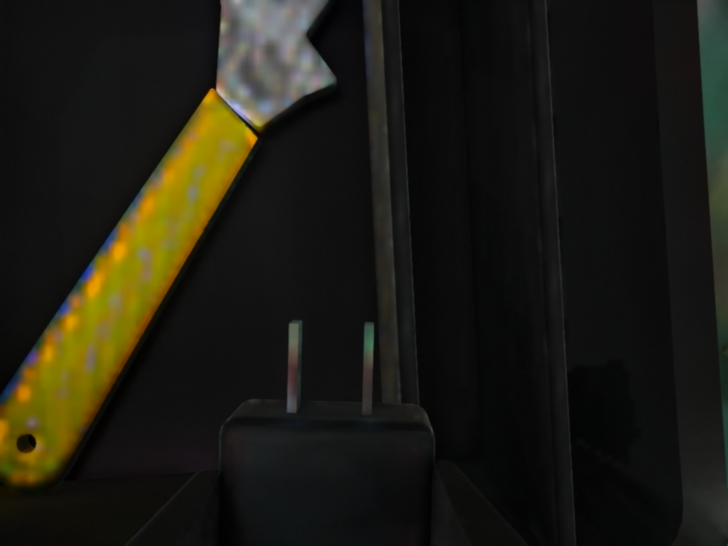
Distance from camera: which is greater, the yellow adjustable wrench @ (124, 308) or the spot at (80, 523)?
the yellow adjustable wrench @ (124, 308)
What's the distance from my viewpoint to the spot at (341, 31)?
23.9 centimetres
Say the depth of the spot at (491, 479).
21.4 centimetres
